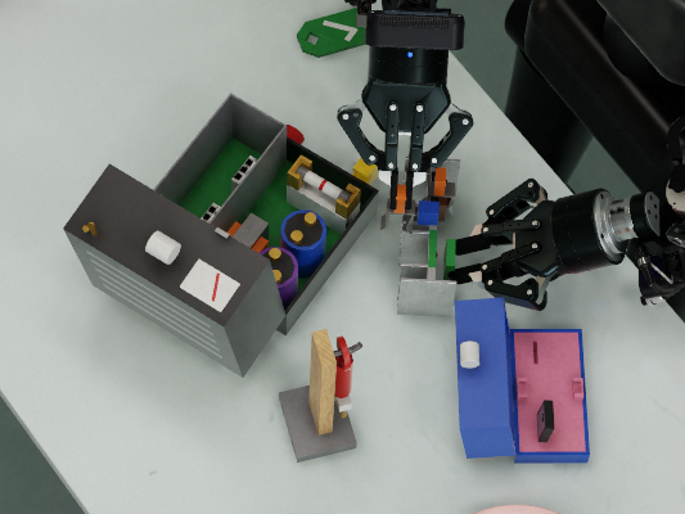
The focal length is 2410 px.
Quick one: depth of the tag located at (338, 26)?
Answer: 2.57 metres.
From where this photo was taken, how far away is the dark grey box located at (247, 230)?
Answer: 2.40 metres.
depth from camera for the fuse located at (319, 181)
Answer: 2.42 metres.
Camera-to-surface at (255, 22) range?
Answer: 2.58 metres.
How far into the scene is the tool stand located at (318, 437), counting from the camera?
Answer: 2.35 metres.
